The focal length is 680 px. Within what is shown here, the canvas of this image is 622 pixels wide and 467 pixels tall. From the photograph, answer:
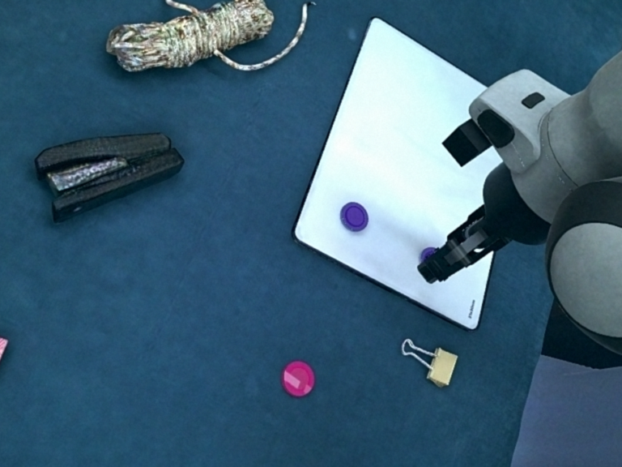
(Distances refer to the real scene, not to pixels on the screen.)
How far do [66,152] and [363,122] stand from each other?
316mm

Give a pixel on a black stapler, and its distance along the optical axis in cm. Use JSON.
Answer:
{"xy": [123, 167], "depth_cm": 58.0}

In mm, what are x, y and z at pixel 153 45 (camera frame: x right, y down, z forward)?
(-142, -169, 610)

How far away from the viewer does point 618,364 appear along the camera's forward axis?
1059mm

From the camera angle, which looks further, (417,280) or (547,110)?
(417,280)

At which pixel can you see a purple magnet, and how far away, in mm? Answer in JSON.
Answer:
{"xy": [359, 215], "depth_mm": 690}

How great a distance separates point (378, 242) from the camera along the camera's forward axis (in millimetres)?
699

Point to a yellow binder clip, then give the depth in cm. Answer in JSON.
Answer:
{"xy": [440, 362], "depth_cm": 68.4}

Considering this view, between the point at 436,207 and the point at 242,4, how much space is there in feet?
0.96

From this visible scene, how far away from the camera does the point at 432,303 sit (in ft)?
2.32

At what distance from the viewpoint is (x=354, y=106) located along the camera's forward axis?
0.74 meters

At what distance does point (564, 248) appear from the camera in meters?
0.39

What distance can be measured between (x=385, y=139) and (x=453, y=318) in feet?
0.66

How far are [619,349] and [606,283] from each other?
46 mm

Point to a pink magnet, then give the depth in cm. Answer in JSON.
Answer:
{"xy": [297, 383], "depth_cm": 61.2}

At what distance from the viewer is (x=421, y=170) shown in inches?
29.58

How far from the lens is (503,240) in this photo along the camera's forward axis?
592mm

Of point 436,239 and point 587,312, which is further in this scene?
point 436,239

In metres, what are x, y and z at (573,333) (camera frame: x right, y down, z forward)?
(0.395, 0.151, 1.055)

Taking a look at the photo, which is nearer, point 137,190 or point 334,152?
point 137,190

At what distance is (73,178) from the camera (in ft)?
1.84
